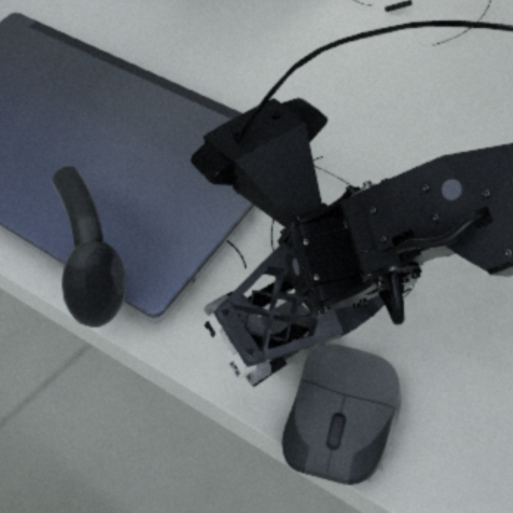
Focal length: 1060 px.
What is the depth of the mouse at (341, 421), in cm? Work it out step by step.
Real size ≈ 9.7 cm
Opposite edges: (323, 478), (364, 350)
Size in pixels = √((364 − 323)² + (478 − 350)²) = 134 px
Distance = focal length × real size / size in pixels = 1060 × 9.7 / 134 = 76.7 cm
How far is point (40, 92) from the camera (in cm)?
101.4
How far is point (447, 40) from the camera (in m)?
1.050
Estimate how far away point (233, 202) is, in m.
0.896
